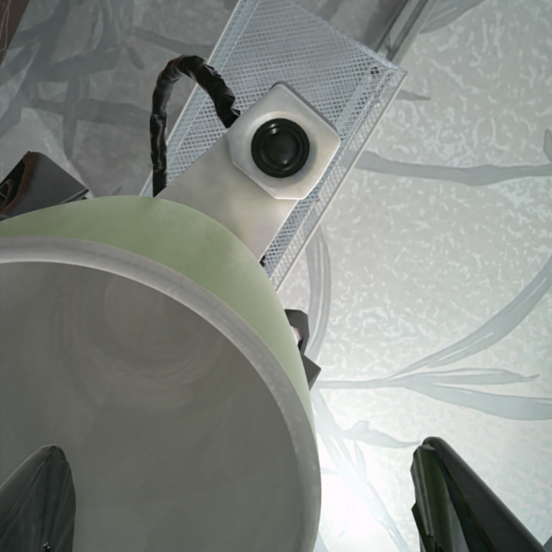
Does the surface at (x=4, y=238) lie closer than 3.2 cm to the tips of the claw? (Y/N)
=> N.
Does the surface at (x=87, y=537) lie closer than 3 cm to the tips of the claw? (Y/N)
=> N.
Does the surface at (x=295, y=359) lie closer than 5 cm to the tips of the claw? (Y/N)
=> Y.
